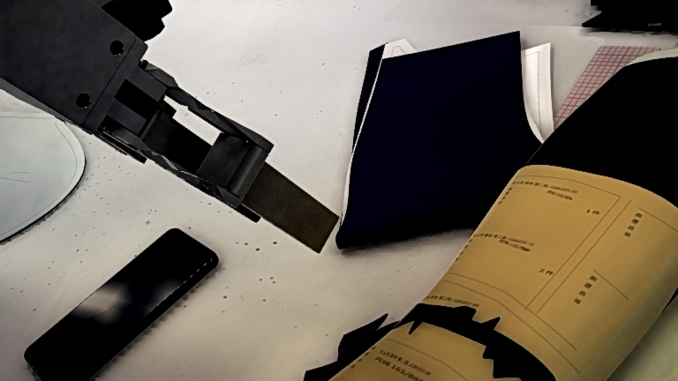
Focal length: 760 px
Camera-wise, the black phone at (158, 281) or the point at (430, 347), which is closer? Use a full sentence.
Answer: Between the black phone at (158, 281) and the point at (430, 347), the lens is nearest to the point at (430, 347).
Please estimate how far the black phone at (158, 281) lies from the point at (369, 270). Use a full sentence.
Answer: Between the black phone at (158, 281) and the point at (369, 270), the distance is 17.9 centimeters.
Answer this for the image: the point at (551, 54) closer to the camera than the point at (478, 188)? (Y/N)
Answer: N
If you measured from the camera, would the point at (222, 272) or the point at (199, 89) be closer? Use a full sentence.
Answer: Comparing the point at (222, 272) and the point at (199, 89), the smaller distance from the camera belongs to the point at (222, 272).
Find the depth of the point at (446, 83). Use a full sentence.
Answer: In camera coordinates, the point at (446, 83) has a depth of 68.1 centimeters.
The point at (369, 270) — depth? Use a full sentence.
Answer: The distance between the lens and the point at (369, 270) is 55.1 centimeters.
Find the distance between the point at (446, 83) and the point at (430, 347). Use a full sentence.
Answer: As the crow flies, the point at (446, 83) to the point at (430, 347) is 34.0 centimeters.
What is the true 3D distance from the point at (222, 272) to the point at (478, 188)? Use a full sentence.
Answer: Going straight from the point at (222, 272) to the point at (478, 188) covers 21.4 centimeters.
